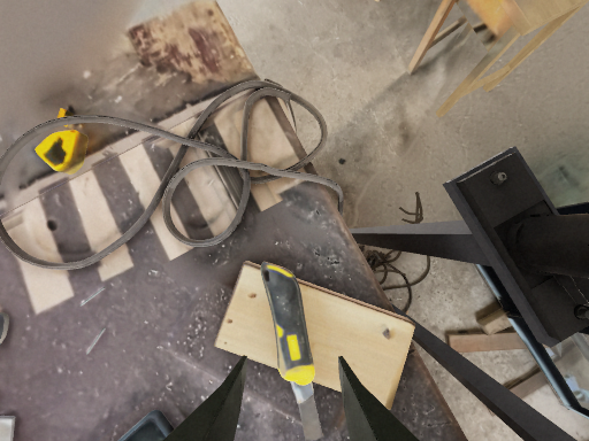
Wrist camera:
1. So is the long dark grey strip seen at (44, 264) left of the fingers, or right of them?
left
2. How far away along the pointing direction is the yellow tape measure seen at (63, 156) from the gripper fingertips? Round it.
3 in
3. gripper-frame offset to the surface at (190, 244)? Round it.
left 5 in, up 4 in, forward 4 in
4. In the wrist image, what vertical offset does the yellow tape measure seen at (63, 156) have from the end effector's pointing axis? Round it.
up 8 in
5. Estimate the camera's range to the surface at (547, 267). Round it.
8 in
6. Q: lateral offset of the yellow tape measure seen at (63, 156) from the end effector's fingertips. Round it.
left 11 in
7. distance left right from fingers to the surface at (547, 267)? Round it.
right 10 in
